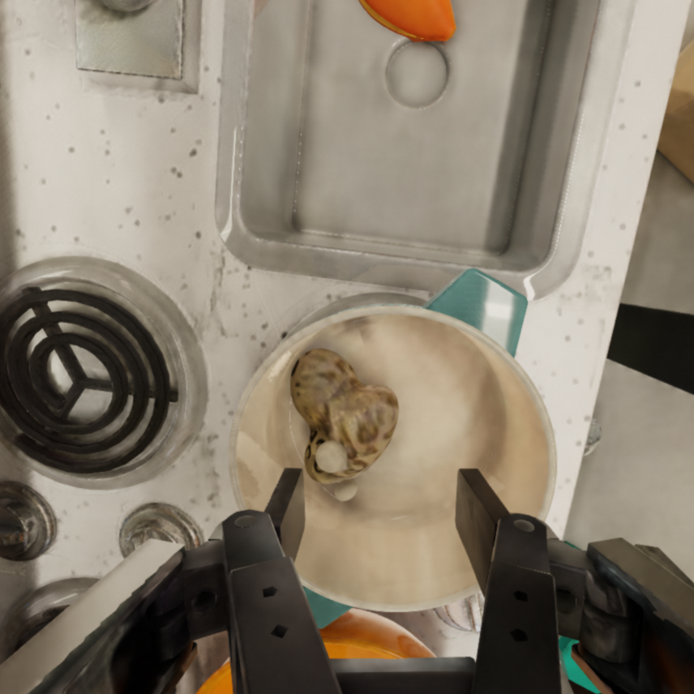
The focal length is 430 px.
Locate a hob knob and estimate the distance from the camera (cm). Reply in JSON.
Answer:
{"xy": [19, 529], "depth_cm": 26.2}

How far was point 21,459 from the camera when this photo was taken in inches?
10.00

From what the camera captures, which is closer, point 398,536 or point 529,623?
point 529,623

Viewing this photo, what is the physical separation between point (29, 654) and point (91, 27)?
0.243 meters

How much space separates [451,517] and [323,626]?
7.8 centimetres

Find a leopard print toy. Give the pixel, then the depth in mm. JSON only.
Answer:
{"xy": [342, 443], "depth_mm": 185}

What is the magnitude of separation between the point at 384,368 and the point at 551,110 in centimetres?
16.8

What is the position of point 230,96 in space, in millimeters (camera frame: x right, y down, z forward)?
(-56, -123, 216)

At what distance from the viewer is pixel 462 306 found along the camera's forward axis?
0.149 m

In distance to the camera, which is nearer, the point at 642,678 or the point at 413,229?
the point at 642,678

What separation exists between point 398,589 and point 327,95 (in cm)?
27.8

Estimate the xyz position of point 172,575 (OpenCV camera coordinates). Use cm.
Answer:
(-3.7, 4.9, 9.2)

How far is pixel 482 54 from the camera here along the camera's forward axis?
260mm

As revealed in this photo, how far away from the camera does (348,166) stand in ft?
0.918

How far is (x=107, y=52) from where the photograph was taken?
0.204m

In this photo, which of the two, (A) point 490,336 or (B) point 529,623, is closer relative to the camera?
(B) point 529,623

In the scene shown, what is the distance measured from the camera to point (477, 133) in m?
0.268

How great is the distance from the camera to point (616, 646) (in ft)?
0.291

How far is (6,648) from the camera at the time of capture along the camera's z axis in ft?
0.925
